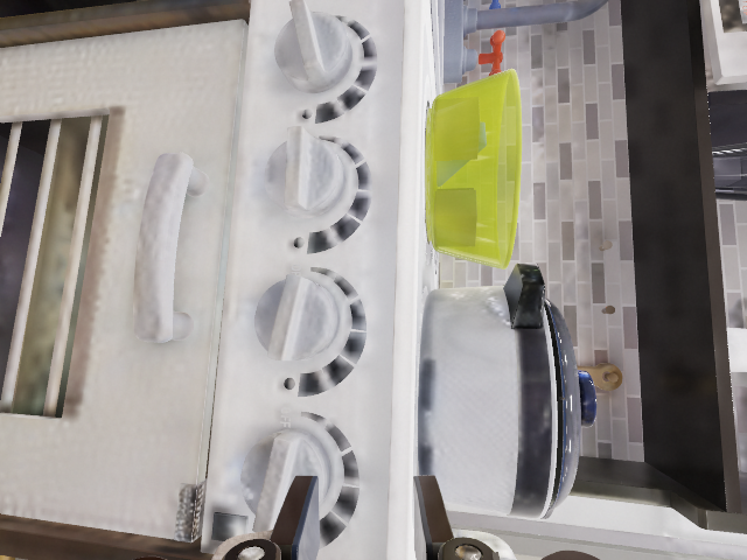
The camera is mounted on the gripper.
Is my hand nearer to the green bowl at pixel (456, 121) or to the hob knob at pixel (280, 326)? the hob knob
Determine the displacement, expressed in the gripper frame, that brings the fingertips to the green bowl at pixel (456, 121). 4.6 cm right / 15.7 cm up / 8.4 cm forward
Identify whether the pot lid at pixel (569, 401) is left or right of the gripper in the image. right
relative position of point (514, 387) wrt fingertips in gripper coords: 6.4 cm right / 2.4 cm up / 5.7 cm forward
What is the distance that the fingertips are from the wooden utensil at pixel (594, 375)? 36.6 cm
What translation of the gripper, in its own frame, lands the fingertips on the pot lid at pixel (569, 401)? 8.9 cm right / 1.8 cm up / 5.7 cm forward
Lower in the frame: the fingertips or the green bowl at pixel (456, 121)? the fingertips
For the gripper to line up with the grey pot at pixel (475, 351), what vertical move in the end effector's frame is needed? 3.9 cm up
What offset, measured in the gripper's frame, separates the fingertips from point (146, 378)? 11.8 cm left / 2.2 cm up / 9.5 cm forward
